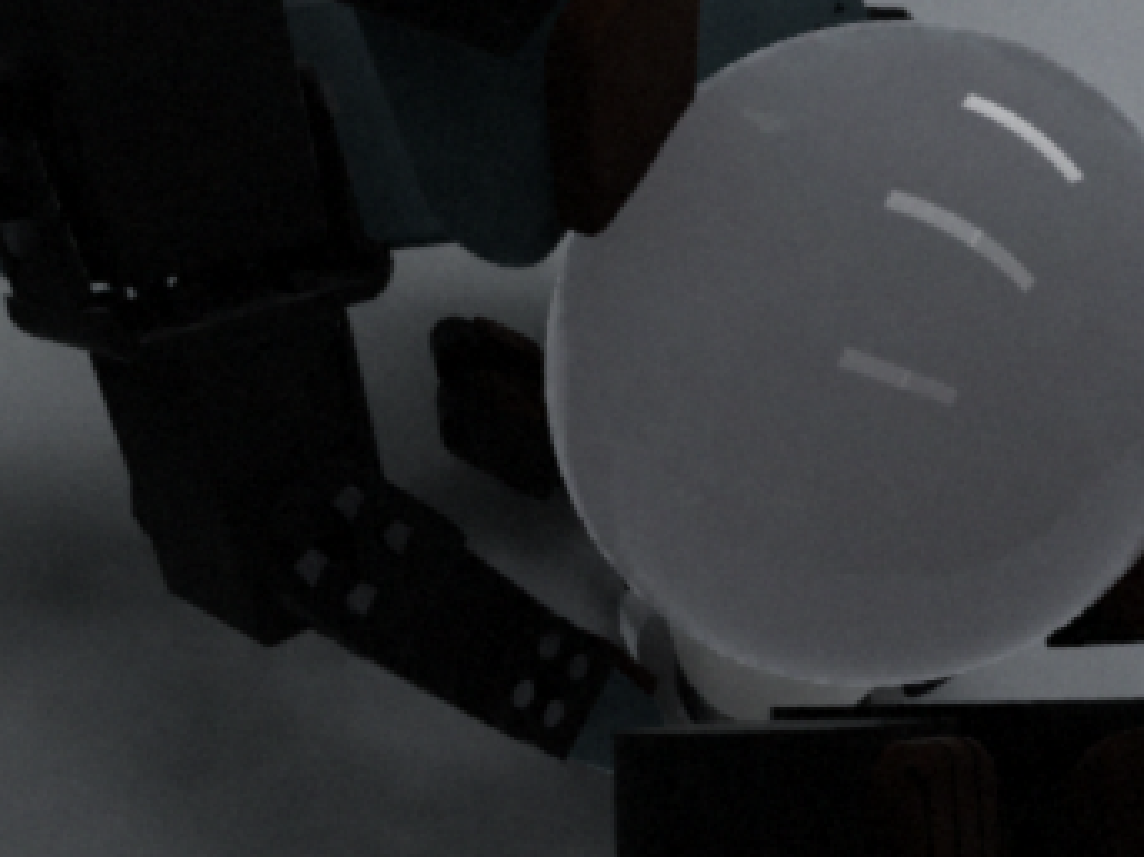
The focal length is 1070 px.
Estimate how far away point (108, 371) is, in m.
0.114
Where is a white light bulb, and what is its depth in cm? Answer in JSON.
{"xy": [972, 285], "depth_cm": 7.4}
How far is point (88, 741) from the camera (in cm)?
21.9
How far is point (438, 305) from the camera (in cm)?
27.5
